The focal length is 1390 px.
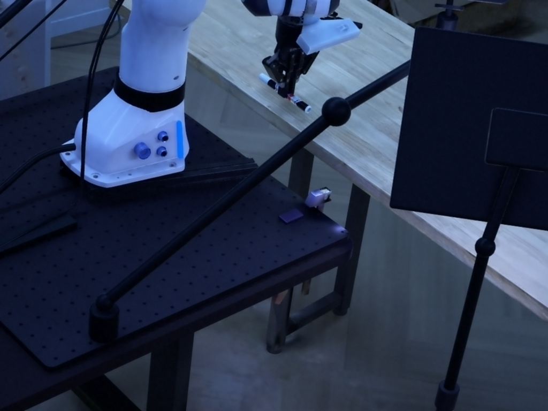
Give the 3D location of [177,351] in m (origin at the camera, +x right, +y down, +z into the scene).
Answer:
(-0.185, 0.281, 2.659)

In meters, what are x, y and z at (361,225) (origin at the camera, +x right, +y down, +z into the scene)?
(0.202, 0.046, 3.196)

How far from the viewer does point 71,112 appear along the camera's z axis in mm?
2520

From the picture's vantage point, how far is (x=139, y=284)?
6.991 feet

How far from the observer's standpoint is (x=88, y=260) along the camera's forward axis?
2.166m

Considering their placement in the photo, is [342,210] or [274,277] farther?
[342,210]

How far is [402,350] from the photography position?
326.1 centimetres

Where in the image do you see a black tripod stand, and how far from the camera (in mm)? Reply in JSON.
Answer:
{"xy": [446, 400], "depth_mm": 2128}

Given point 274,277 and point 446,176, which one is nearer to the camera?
point 446,176

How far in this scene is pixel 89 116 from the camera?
7.567ft

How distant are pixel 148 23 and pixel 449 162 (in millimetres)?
533

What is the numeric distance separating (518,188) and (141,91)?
657 mm

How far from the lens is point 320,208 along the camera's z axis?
2368mm

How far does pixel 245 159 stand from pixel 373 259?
120.1cm

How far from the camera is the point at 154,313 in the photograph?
2.079 m

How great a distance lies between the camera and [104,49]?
4.290 meters

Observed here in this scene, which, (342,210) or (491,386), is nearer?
(491,386)

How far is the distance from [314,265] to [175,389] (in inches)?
23.53
